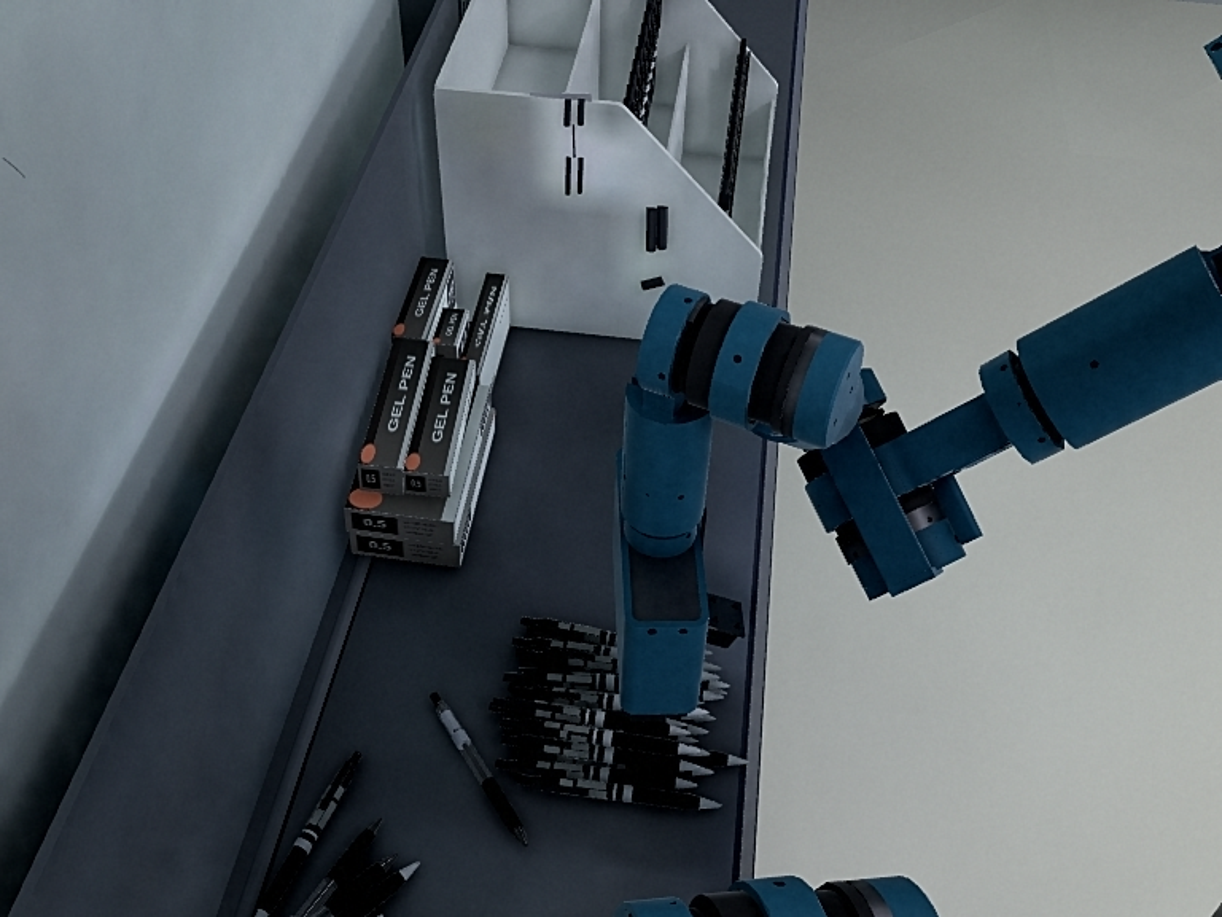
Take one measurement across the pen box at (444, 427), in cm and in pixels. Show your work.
Physical size ≈ 4.1 cm
Edge pixels: (415, 421), (464, 431)
Size in the image = √((464 − 415)² + (431 − 421)²) = 50 px
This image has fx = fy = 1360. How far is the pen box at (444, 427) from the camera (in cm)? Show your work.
Distance = focal length × physical size ÷ size in the image = 1360 × 4.1 ÷ 50 = 111.5 cm
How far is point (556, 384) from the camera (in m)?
1.238
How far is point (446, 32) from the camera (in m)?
1.245
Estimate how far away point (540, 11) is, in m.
1.372
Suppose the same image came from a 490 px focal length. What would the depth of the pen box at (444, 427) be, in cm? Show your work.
Distance = focal length × physical size ÷ size in the image = 490 × 4.1 ÷ 50 = 40.2 cm
